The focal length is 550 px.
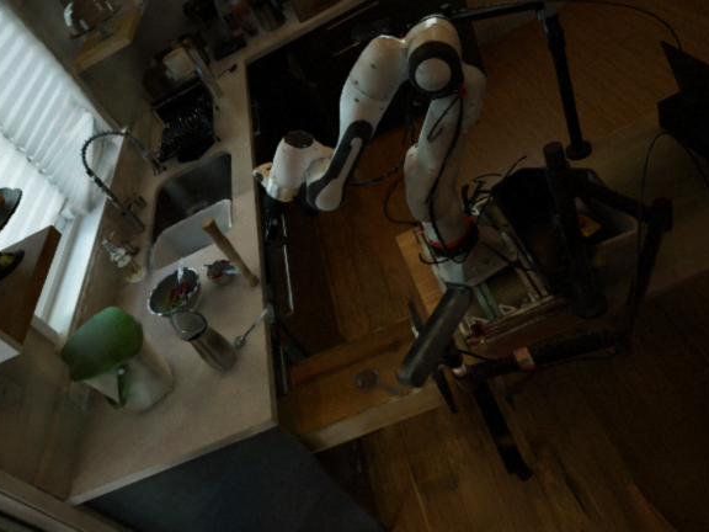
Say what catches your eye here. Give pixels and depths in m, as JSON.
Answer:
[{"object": "dish rack", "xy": [174, 108], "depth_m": 2.777}, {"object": "wooden rolling pin", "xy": [213, 229], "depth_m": 1.565}, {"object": "glass soap dispenser", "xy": [134, 275], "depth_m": 2.013}, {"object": "white bin", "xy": [121, 354], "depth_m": 1.400}]

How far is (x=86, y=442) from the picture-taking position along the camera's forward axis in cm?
156.0

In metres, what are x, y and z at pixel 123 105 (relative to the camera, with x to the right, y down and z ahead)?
(-1.247, -0.868, 2.891)

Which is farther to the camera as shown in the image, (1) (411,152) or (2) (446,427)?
(2) (446,427)

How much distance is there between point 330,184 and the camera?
129.4 centimetres

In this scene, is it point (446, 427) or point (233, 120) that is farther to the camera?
point (233, 120)

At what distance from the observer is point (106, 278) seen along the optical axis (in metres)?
2.033

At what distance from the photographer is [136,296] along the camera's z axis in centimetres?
197.0

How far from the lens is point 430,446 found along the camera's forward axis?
84.42 inches

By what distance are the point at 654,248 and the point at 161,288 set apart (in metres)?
1.466

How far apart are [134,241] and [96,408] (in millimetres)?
818

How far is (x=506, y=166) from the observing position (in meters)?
3.047

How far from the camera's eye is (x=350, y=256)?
3063mm

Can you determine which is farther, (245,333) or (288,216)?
(288,216)

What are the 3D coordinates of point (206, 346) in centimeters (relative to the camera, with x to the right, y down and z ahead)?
(-40.0, 21.7, 145.3)

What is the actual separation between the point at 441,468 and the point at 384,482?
0.740ft

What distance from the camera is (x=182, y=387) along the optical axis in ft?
5.105

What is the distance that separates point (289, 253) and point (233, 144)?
1.943 feet
